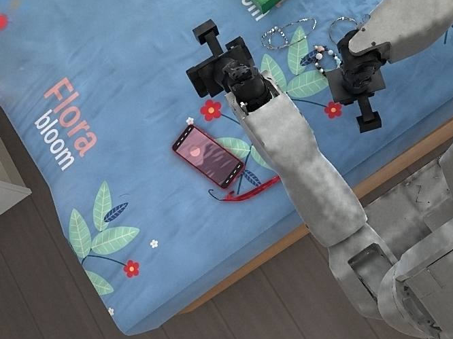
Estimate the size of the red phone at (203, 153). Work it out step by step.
Real size ≈ 16.5 cm
Edges: (180, 135), (236, 178)
Size in the image = sqrt((236 - 180)^2 + (178 - 135)^2) = 71 px
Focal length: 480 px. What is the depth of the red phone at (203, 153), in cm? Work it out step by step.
Depth = focal length * real size / size in the image = 480 * 16.5 / 71 = 111.5 cm
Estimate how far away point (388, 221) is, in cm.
130.1
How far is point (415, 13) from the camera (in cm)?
76.5
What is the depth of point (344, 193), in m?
0.849
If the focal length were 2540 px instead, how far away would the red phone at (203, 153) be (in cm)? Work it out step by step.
Depth = focal length * real size / size in the image = 2540 * 16.5 / 71 = 590.3 cm
